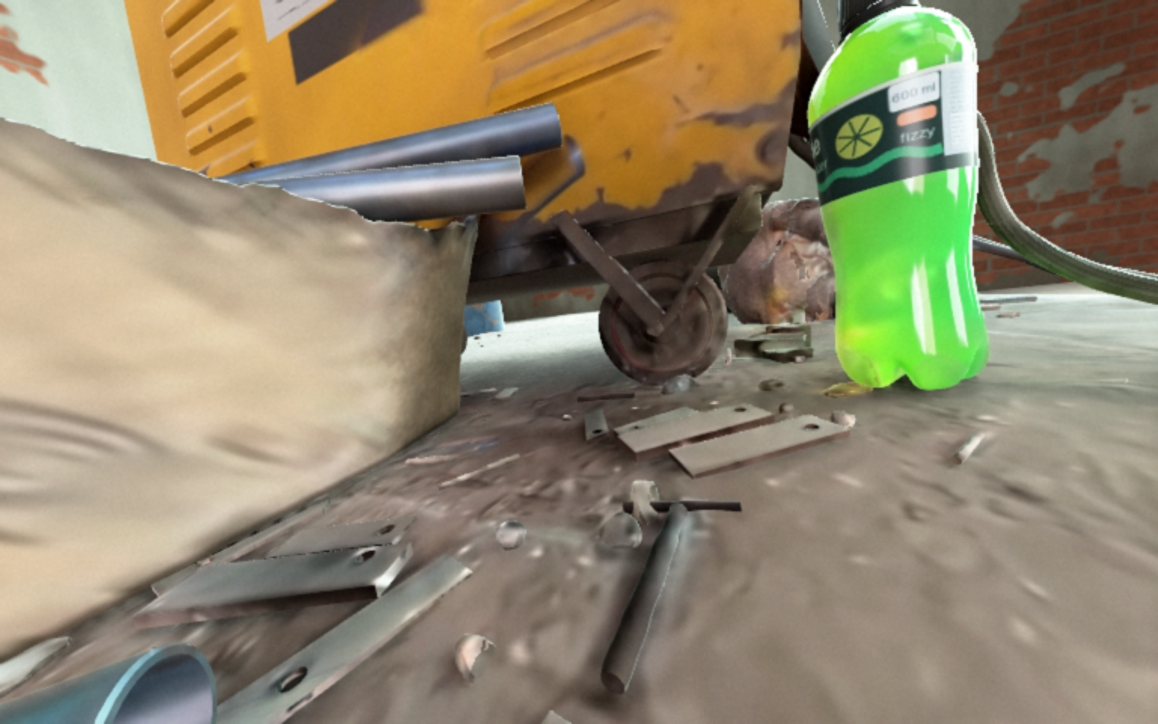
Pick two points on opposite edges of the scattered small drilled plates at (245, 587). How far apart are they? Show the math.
Physical size ≈ 7.9 cm
Opposite edges: (155, 599), (402, 567)
Size in pixels = √((402 - 155)² + (599 - 567)²) = 249 px
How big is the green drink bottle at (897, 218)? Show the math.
Physical size ≈ 17.3 cm
Opposite edges: (888, 10), (905, 374)
Size in pixels = √((905 - 888)² + (374 - 10)²) = 364 px
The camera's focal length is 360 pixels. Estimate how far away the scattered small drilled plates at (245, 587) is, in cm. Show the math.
Depth = focal length × physical size / size in pixels = 360 × 7.9 / 249 = 11.4 cm
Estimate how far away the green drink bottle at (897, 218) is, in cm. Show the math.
Depth = focal length × physical size / size in pixels = 360 × 17.3 / 364 = 17.1 cm
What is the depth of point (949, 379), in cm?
17.8
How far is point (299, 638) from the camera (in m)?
0.095
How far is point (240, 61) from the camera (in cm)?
35.9
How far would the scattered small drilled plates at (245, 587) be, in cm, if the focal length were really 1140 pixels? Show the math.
Depth = focal length × physical size / size in pixels = 1140 × 7.9 / 249 = 36.2 cm
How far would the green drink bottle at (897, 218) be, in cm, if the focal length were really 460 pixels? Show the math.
Depth = focal length × physical size / size in pixels = 460 × 17.3 / 364 = 21.9 cm
